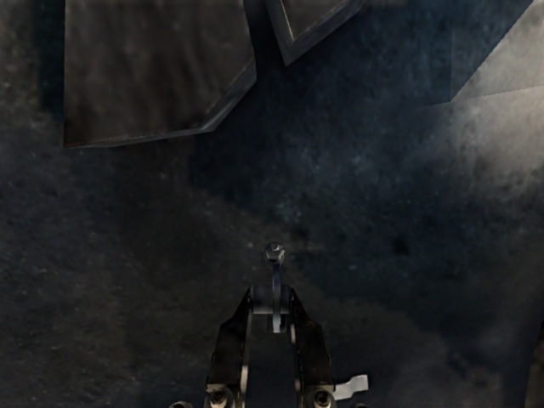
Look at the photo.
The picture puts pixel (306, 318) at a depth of 11.8 cm.
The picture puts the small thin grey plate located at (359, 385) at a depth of 22.8 cm.
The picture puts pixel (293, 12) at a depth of 11.4 cm.
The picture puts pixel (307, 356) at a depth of 9.9 cm.
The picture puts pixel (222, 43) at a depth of 11.4 cm.
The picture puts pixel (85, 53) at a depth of 11.2 cm.
